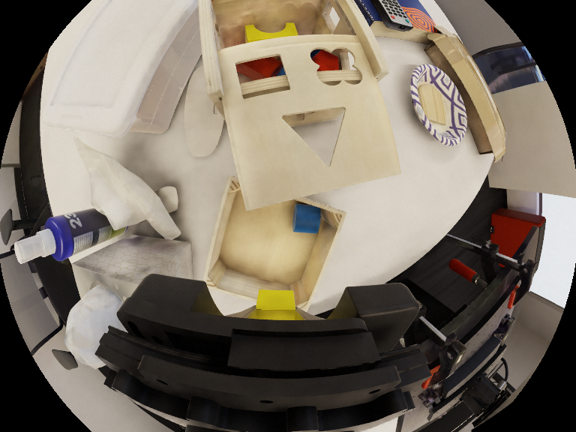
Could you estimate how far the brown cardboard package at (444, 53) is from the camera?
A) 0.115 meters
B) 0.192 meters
B) 0.192 meters
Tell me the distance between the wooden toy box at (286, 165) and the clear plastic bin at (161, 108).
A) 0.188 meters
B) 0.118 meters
A) 0.188 meters
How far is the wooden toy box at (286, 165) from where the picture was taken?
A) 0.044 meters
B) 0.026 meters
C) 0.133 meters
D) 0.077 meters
C) 0.133 meters
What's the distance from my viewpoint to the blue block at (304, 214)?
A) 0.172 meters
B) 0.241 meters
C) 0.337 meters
B) 0.241 meters
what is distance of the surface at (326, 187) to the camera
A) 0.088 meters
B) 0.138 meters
B) 0.138 meters
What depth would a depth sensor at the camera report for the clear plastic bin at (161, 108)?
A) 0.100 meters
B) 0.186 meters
B) 0.186 meters
